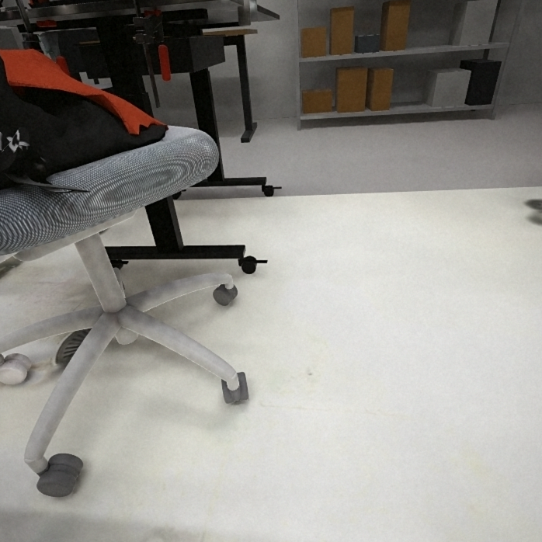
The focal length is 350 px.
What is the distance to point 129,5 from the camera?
760 millimetres

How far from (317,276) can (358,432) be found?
588 mm

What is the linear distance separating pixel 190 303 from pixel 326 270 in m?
0.479

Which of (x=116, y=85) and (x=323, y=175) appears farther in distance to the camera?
(x=323, y=175)

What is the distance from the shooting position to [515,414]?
0.736 metres

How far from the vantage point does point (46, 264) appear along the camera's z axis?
4.697ft

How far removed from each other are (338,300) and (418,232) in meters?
0.567

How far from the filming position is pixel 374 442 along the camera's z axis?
71.0 cm

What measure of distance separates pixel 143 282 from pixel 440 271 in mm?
1037

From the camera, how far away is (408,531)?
22.70 inches

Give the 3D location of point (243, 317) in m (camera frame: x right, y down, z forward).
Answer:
(-0.083, 0.142, 1.066)

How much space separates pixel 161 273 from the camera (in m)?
1.309

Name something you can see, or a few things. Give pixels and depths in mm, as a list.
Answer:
- red cloth [18, 64]: 562 mm
- grey chair [147, 175]: 549 mm

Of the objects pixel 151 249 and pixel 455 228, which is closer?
pixel 151 249

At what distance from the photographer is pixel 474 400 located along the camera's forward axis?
77.2 centimetres

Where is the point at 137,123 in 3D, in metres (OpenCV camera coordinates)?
(-0.222, -0.245, 0.597)

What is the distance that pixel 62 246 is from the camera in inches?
25.57

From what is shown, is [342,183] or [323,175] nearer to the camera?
[342,183]
